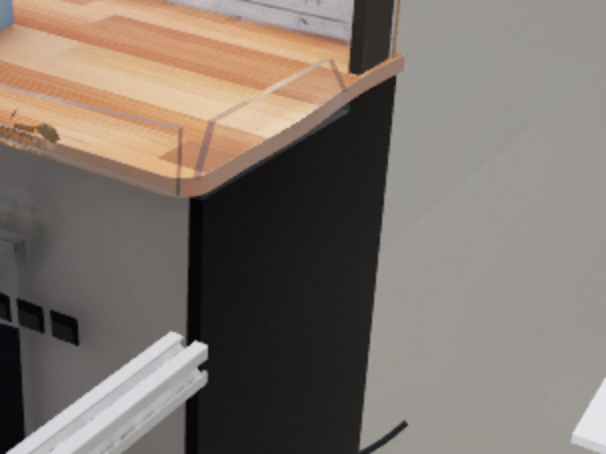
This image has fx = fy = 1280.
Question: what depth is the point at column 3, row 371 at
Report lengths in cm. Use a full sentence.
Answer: From where the picture was taken, the point at column 3, row 371 is about 83.3 cm away.

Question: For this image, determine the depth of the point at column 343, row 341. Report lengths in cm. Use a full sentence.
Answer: The range from the camera to the point at column 343, row 341 is 93.8 cm.

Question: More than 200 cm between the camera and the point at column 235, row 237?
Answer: No

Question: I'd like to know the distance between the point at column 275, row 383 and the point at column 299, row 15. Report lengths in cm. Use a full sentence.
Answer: The point at column 275, row 383 and the point at column 299, row 15 sit about 25.7 cm from each other.

